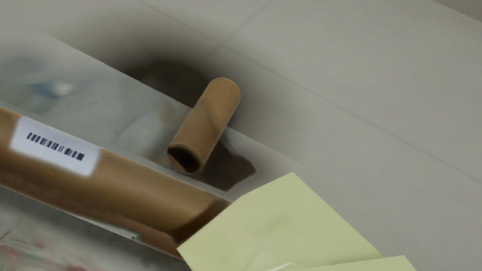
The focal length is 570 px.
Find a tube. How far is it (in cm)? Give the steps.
Position in the image: (218, 95)
Edges: (188, 115), (221, 134)
Size in the image = sqrt((221 - 188)^2 + (134 - 115)^2) = 38 px
Real size ≈ 4.8 cm
Distance from the camera = focal length * real size / size in the image = 570 * 4.8 / 38 = 72.0 cm
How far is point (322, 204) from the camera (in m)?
0.585
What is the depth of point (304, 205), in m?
0.576
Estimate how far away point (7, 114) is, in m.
0.578
